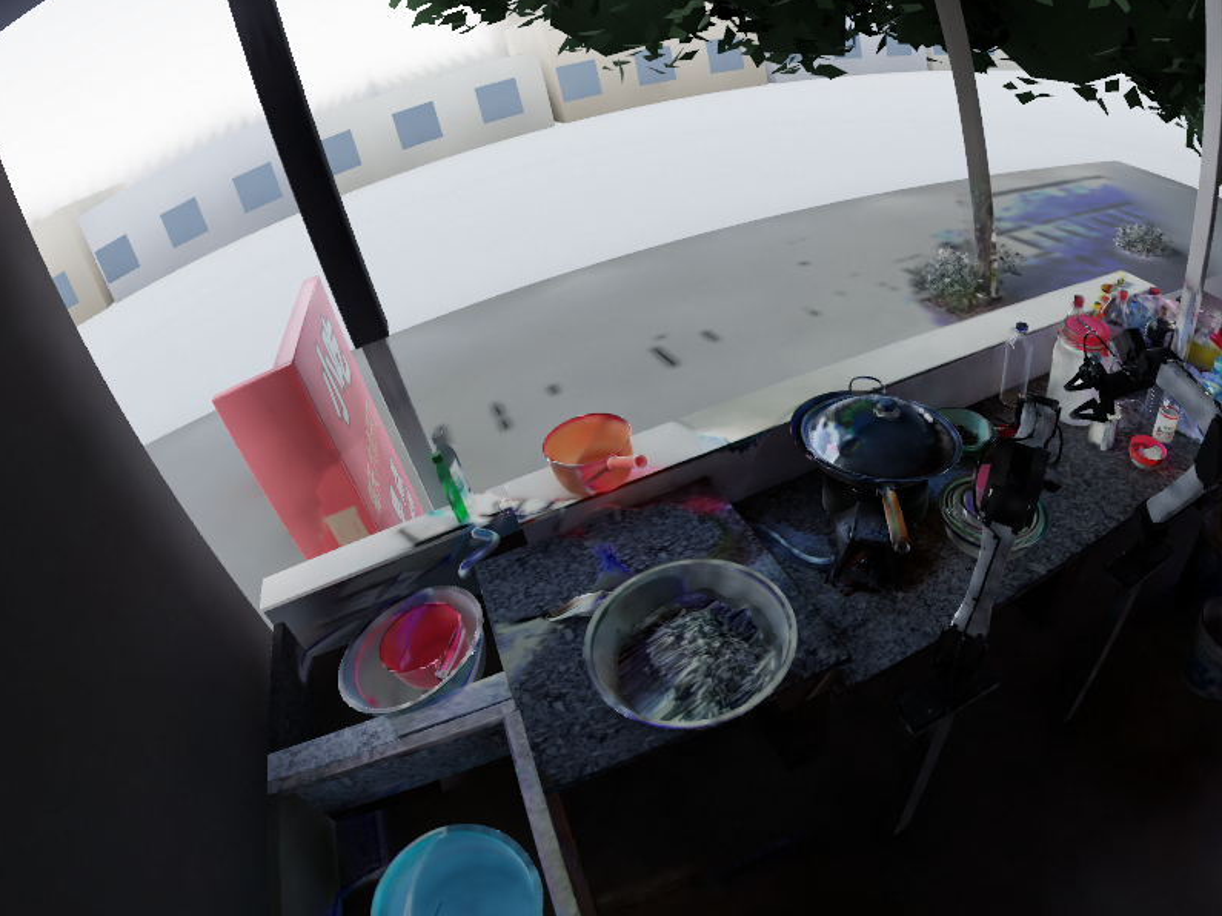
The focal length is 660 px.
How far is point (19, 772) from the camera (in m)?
0.50
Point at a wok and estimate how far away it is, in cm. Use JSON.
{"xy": [889, 489], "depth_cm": 119.4}
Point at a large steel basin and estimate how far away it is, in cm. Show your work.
Pixel: (706, 572)
Endpoints: (584, 666), (796, 623)
Apparent span = √((796 − 584)² + (666 − 623)²) = 216 px
True span ≈ 35.0 cm
Distance from the camera = focal length × true span / apparent span = 660 × 35.0 / 216 = 106.9 cm
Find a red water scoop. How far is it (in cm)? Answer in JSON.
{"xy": [426, 655], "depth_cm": 142.8}
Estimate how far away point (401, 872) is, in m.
1.05
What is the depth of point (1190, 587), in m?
1.62
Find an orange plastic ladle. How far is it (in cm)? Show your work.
Pixel: (594, 451)
Endpoints: (553, 473), (631, 434)
Apparent span = √((631 − 553)² + (473 − 434)²) = 87 px
True span ≈ 18.8 cm
Distance from the camera = focal length × true span / apparent span = 660 × 18.8 / 87 = 142.6 cm
